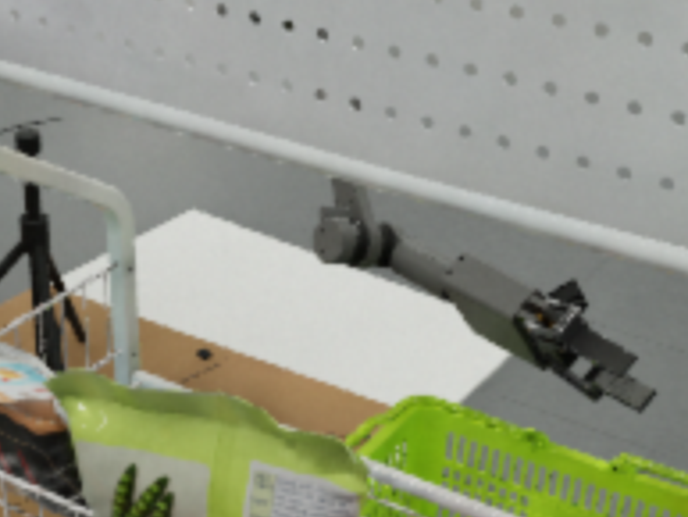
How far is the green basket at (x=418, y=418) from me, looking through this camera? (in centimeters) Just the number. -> 128.8
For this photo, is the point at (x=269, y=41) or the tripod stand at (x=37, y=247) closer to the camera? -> point at (x=269, y=41)
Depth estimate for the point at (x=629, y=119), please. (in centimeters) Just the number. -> 48.0
